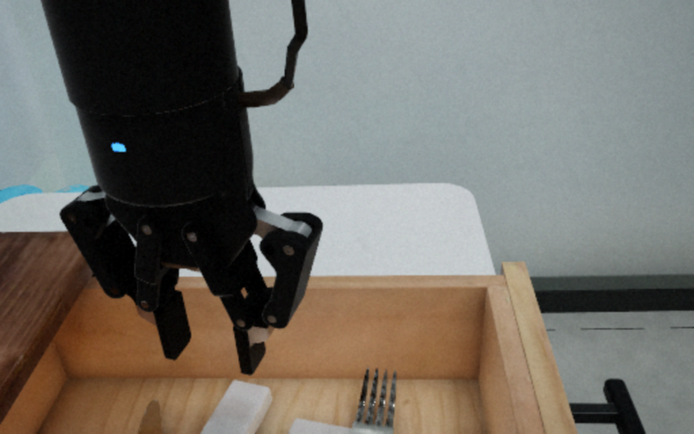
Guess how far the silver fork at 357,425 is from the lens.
It's 422 mm away.

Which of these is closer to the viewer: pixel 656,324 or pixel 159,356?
Pixel 159,356 is the nearer one.

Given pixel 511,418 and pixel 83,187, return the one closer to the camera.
Pixel 511,418 is closest.

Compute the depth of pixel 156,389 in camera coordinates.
Looks like 480 mm.

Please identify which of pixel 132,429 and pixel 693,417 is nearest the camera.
pixel 132,429

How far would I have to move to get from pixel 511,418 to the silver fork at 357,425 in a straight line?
~115 mm

